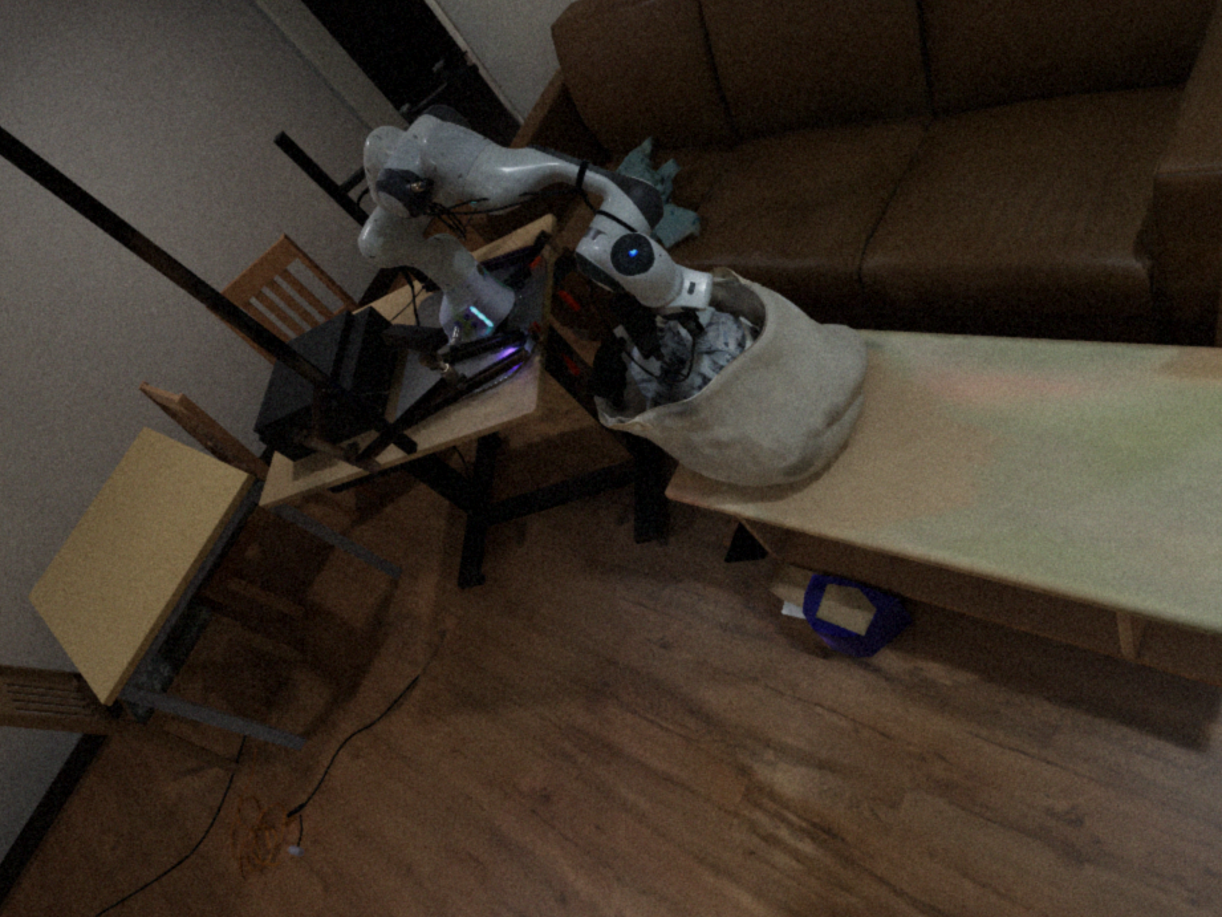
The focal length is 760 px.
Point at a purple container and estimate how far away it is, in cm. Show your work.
Location: (815, 596)
Edge pixels: (825, 642), (848, 580)
Apparent size = sqrt((848 - 825)^2 + (642 - 580)^2) = 66 px
Real size: about 16.1 cm
Distance = focal length * real size / apparent size = 760 * 16.1 / 66 = 185.4 cm
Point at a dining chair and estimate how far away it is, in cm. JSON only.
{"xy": [277, 255], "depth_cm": 291.2}
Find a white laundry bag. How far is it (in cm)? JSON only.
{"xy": [779, 434], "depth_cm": 145.8}
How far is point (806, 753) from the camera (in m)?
1.789
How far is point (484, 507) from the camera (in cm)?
272.3
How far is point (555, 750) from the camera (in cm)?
217.7
